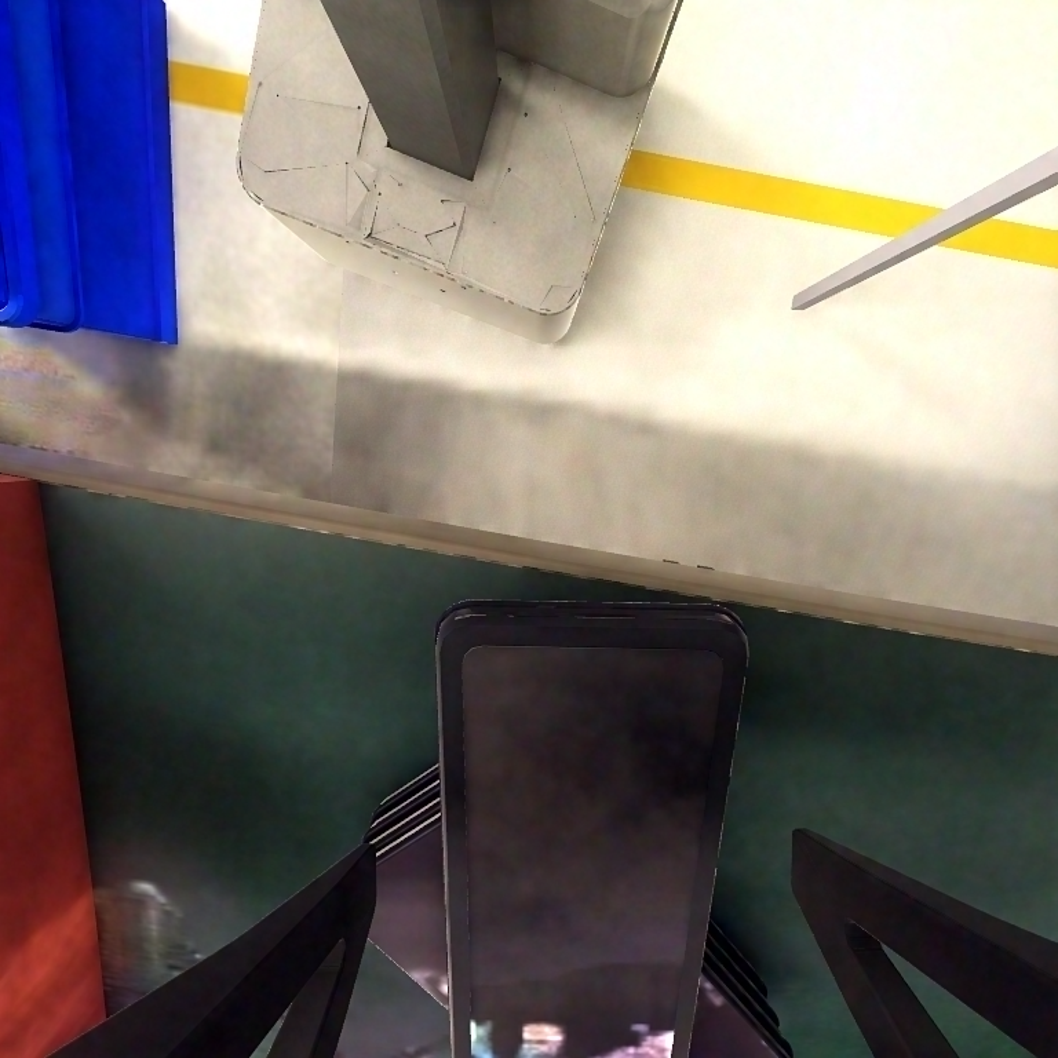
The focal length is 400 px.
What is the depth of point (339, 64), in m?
0.52
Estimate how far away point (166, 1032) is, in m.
0.04
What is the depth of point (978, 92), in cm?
72.2
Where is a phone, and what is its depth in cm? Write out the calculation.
Pixel: (623, 748)
Opposite edges: (440, 828), (723, 828)
Size in the image = 723 − 440 = 283 px
Physical size ≈ 7.2 cm
Depth = focal length × physical size / size in the image = 400 × 7.2 / 283 = 10.2 cm
